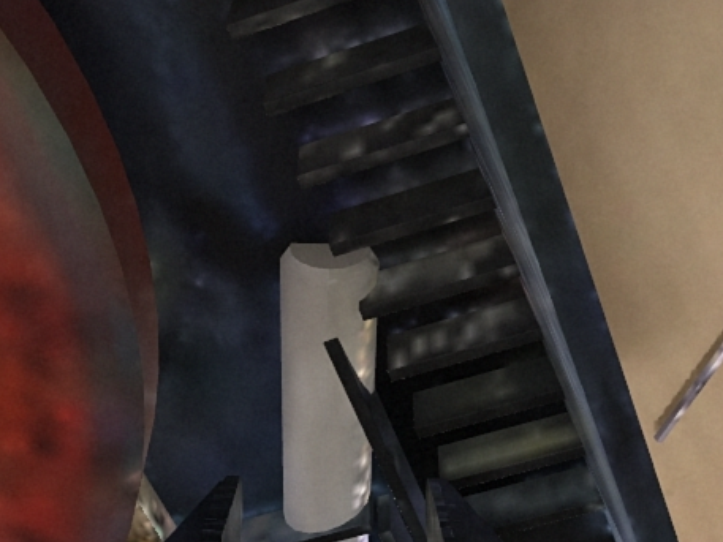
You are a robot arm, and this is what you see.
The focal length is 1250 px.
the spot at pixel (359, 375) ↔ the pale grey cylinder at (310, 307) distance:
1.3cm
the pale grey cylinder at (310, 307) depth from viewpoint:
16.0cm
camera-to-spot at pixel (103, 15) distance:
14.7cm
